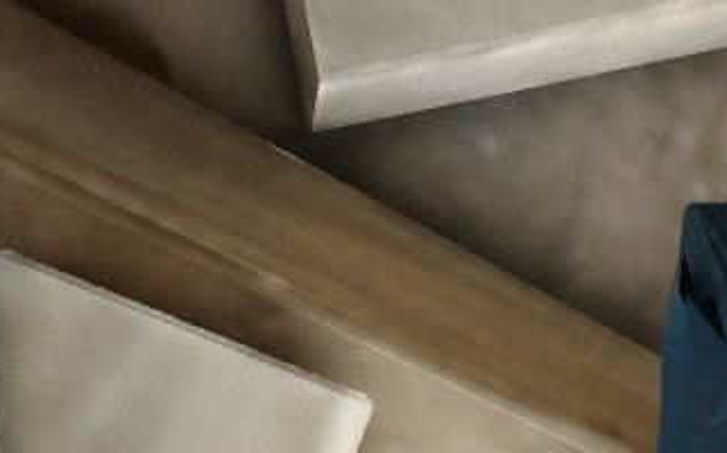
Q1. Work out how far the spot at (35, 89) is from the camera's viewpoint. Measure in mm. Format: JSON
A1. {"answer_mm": 140}

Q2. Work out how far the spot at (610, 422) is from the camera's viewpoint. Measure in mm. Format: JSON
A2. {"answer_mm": 131}

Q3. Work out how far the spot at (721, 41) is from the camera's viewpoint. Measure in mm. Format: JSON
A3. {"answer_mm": 157}

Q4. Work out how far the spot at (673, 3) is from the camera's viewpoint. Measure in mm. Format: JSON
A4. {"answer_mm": 148}

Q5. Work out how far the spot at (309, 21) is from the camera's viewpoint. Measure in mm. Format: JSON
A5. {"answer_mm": 145}

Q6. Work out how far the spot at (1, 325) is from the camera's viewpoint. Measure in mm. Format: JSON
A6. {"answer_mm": 112}

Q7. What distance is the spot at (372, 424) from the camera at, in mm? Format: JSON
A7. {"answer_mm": 127}

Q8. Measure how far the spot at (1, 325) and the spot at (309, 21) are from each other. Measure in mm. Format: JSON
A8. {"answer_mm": 43}

